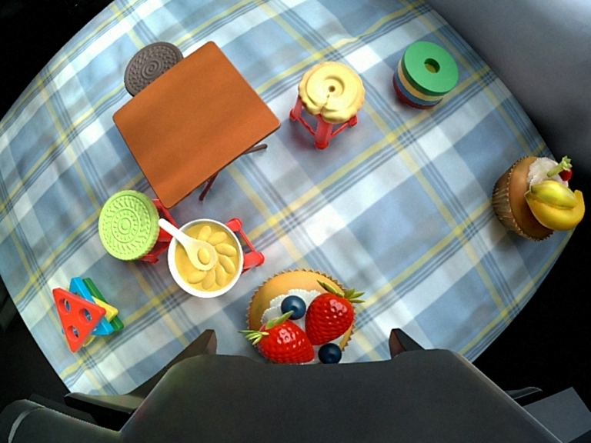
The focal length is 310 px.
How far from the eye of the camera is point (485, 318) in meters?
0.216

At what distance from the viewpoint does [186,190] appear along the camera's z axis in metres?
0.148

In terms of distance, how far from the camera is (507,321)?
0.708 ft

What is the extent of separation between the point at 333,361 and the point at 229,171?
0.148m

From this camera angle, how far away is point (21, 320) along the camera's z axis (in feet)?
1.484

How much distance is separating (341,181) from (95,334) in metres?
0.222

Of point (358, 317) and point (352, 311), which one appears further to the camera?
point (358, 317)

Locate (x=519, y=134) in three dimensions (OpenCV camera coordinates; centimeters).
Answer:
(20.4, -8.0, 22.2)

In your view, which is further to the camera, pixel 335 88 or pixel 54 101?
pixel 54 101

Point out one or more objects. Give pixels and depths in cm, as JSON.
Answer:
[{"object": "small table", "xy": [189, 137], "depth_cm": 14.9}, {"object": "strawberry cupcake", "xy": [290, 318], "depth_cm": 15.5}, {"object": "small tart", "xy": [337, 84], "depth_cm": 17.6}, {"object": "light green disc", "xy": [125, 231], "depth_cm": 17.1}, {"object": "red triangle", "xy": [96, 315], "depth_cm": 18.3}]

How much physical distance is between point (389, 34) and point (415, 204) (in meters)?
0.151

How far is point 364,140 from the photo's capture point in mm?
222

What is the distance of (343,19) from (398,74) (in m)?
0.077

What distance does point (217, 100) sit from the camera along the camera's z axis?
15.0cm

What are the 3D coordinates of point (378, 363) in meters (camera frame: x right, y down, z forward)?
(0.010, 0.017, 0.034)

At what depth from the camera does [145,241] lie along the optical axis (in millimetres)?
171

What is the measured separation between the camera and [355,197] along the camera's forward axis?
220 mm
